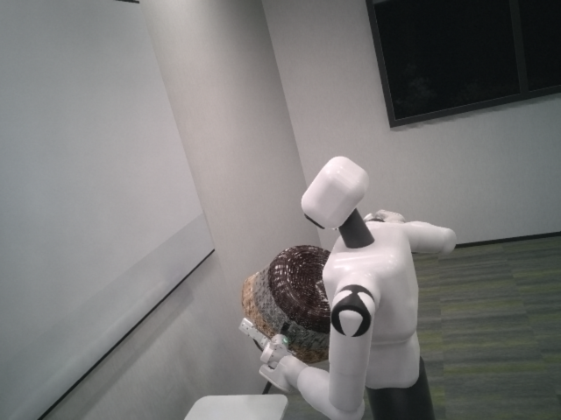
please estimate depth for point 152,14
7.6 feet.
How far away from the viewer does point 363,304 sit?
3.3 feet.
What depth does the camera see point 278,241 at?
11.3 feet.
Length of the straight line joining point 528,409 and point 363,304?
5.7 feet.
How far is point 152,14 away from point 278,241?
5.6 feet.
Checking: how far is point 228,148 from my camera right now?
9.5 feet.
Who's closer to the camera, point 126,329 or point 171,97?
Point 126,329.
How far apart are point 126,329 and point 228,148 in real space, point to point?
4.6 feet.
